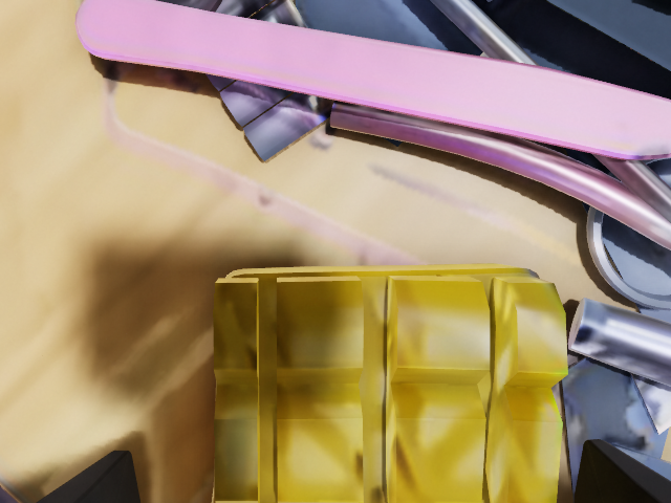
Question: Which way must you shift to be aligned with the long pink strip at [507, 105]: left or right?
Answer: right

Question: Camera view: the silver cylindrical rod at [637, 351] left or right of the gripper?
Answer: right

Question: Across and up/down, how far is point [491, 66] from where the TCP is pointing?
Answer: right: 0.022 meters and up: 0.064 meters

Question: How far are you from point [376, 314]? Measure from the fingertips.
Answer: 0.028 meters

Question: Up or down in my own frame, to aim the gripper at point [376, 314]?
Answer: up

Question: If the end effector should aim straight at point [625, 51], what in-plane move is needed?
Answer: right: 0.049 meters and up: 0.065 meters

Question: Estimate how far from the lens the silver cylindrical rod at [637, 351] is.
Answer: 0.110 meters

